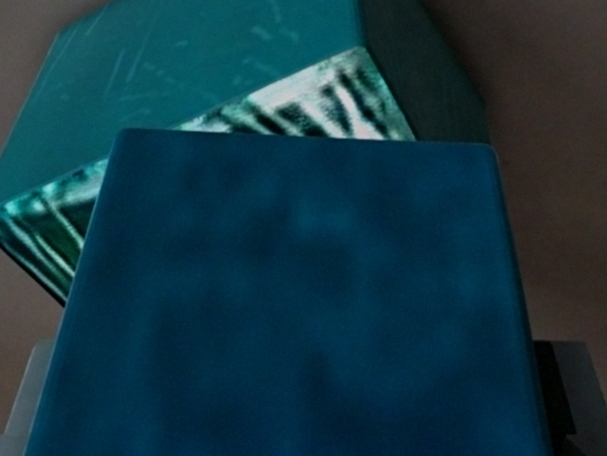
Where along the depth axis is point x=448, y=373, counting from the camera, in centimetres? 9.0 cm
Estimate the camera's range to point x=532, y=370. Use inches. 3.6 in
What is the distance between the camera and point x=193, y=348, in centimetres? 9.2 cm
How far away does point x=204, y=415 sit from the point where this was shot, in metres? 0.086 m
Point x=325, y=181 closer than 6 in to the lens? yes
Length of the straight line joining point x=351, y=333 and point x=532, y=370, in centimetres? 2.0 cm
